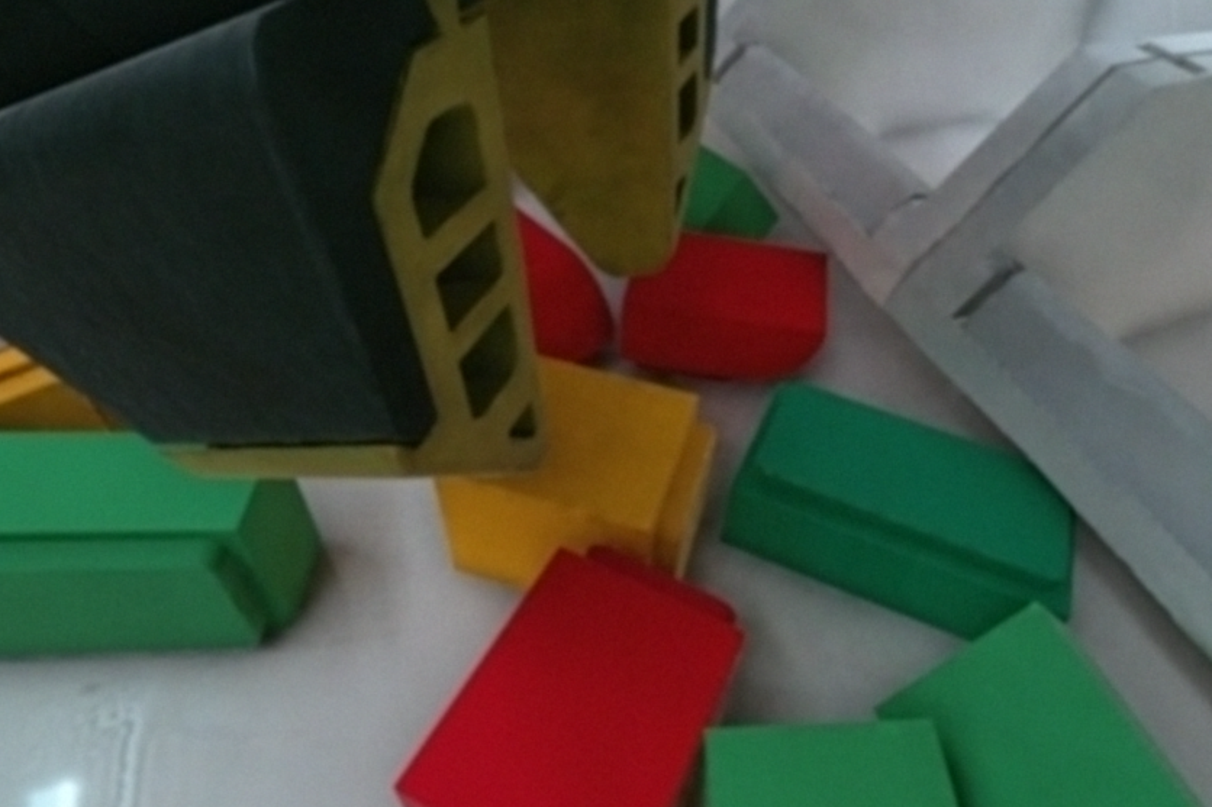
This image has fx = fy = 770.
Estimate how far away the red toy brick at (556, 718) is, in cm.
10.2
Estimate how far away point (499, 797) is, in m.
0.095
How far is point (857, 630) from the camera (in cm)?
15.0
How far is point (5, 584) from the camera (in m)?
0.115
